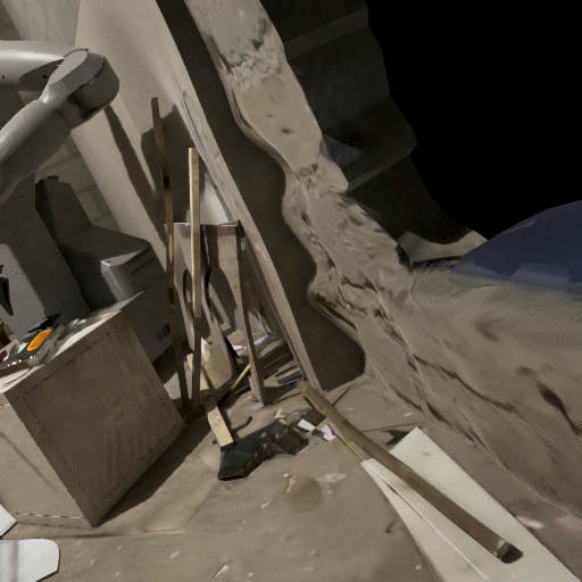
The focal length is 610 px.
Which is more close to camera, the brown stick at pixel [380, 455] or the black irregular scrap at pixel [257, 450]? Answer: The brown stick is closer.
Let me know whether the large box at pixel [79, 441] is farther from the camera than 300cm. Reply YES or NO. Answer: NO
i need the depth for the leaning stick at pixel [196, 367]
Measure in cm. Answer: I'd estimate 140.4cm.
